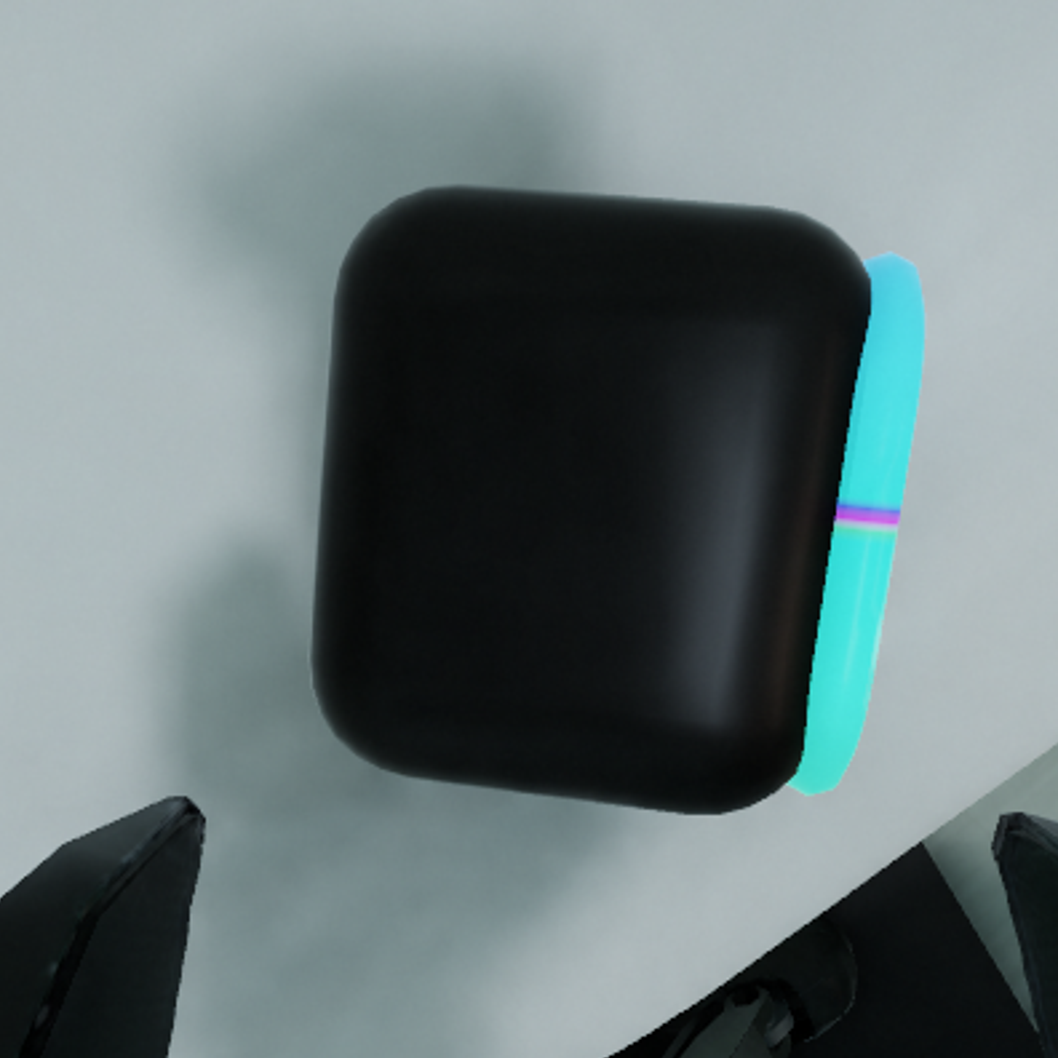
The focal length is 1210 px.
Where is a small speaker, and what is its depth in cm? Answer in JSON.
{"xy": [615, 442], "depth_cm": 14.2}
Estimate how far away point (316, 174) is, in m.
0.220
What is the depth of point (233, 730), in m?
0.237
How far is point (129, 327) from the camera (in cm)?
22.9
